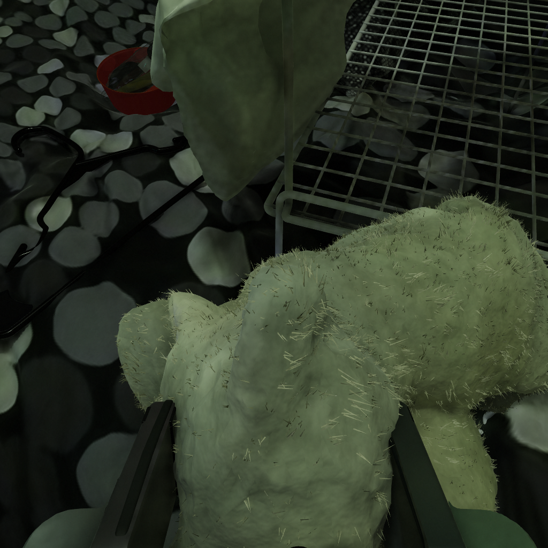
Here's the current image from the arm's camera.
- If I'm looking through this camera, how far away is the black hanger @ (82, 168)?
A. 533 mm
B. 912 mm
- A
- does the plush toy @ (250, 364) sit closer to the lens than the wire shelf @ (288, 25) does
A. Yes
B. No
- A
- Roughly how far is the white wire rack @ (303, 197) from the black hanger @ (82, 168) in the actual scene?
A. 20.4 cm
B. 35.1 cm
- B
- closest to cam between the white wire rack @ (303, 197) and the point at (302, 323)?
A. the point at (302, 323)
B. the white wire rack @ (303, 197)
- A
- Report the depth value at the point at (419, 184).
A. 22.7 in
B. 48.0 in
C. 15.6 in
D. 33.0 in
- A
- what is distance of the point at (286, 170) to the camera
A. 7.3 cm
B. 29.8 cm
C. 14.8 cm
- B
